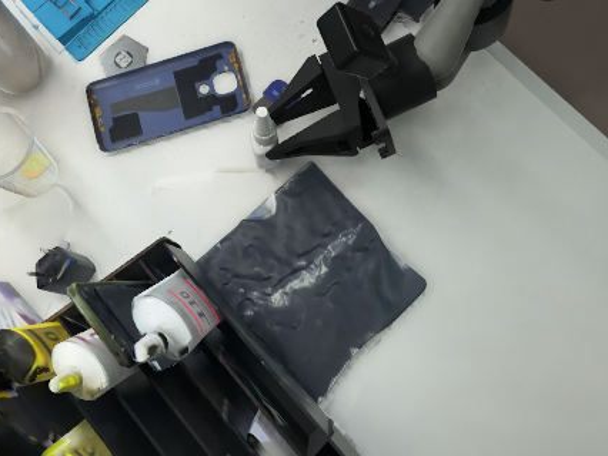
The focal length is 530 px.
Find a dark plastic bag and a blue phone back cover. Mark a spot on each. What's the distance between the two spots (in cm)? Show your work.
Dark plastic bag: at (327, 287), depth ≈ 48.4 cm
Blue phone back cover: at (174, 103), depth ≈ 53.7 cm
Difference across the image ≈ 23.2 cm
Depth difference = 53.7 − 48.4 = 5.3 cm
Distance = √(difference across the image² + depth difference²) = √(23.2² + 5.3²) = 23.8 cm
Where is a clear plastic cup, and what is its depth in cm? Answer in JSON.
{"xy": [2, 137], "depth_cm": 51.0}
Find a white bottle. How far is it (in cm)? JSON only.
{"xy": [261, 163], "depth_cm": 48.5}
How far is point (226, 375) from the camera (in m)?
0.474
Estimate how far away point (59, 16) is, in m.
0.552
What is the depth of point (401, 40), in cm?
41.8
